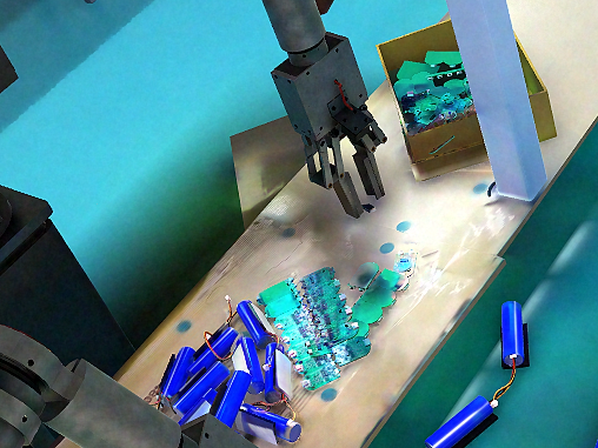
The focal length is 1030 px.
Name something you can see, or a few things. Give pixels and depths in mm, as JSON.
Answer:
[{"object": "circuit board", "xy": [313, 286], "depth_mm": 1140}]

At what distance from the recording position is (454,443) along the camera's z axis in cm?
93.1

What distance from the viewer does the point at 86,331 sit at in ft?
4.364

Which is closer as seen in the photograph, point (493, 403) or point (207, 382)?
point (493, 403)

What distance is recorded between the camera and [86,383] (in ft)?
2.263

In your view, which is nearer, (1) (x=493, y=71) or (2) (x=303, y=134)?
(1) (x=493, y=71)

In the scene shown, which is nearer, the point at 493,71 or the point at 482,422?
the point at 482,422

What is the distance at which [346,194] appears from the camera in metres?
1.172

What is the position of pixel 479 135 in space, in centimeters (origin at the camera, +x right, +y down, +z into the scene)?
(20.8, -10.2, 118.8)

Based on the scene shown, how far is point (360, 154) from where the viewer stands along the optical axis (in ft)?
3.879

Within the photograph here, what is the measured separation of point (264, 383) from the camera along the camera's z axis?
1049 millimetres

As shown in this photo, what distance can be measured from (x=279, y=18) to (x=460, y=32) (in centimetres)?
18.0

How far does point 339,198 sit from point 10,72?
1.317 ft

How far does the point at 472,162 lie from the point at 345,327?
270mm

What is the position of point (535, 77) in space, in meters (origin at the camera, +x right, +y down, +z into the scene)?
(0.275, -0.171, 1.201)

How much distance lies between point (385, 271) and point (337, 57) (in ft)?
0.773

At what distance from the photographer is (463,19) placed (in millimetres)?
1004

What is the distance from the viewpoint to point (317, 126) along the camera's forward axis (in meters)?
1.096
